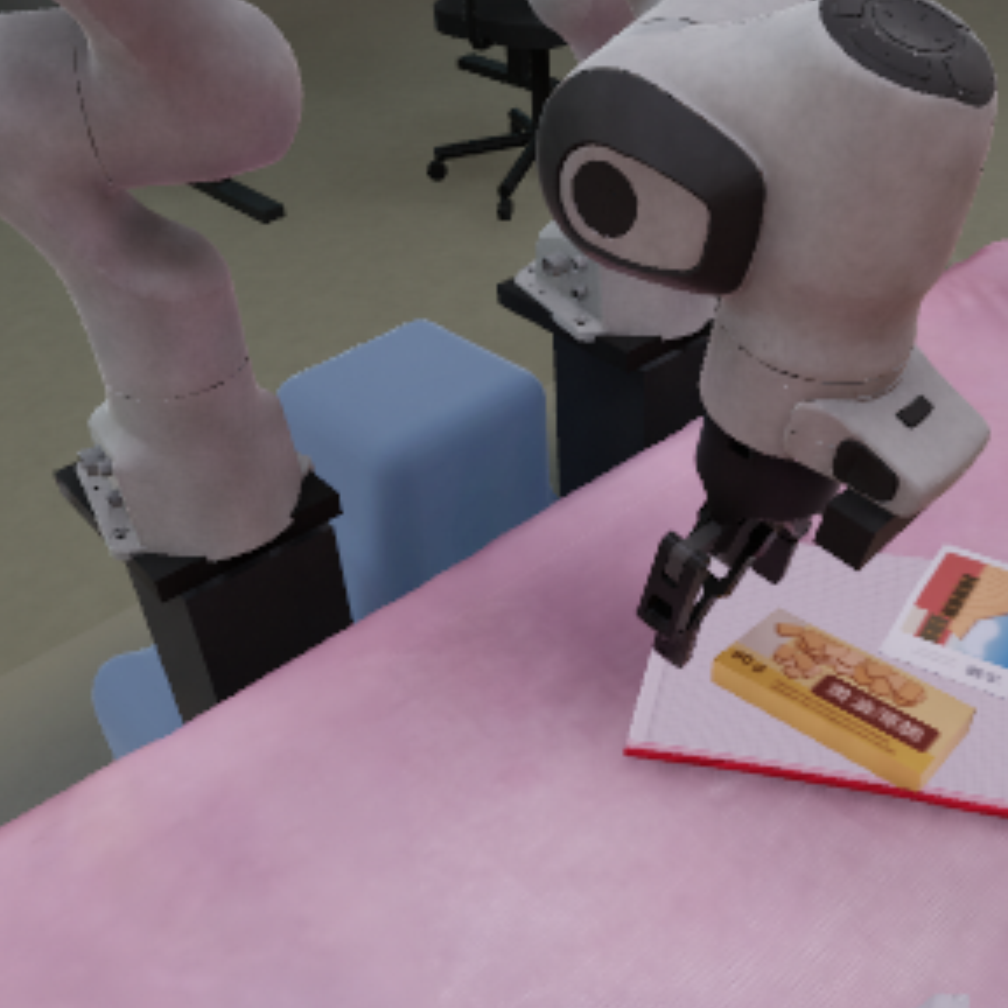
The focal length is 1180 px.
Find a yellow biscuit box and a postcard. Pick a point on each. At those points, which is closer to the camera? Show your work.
Yellow biscuit box: at (869, 712), depth: about 76.3 cm
Postcard: at (974, 603), depth: about 86.3 cm
Depths: 76.3 < 86.3
Closer: yellow biscuit box
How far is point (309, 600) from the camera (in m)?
1.018
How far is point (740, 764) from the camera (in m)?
0.759
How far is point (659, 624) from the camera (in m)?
0.610
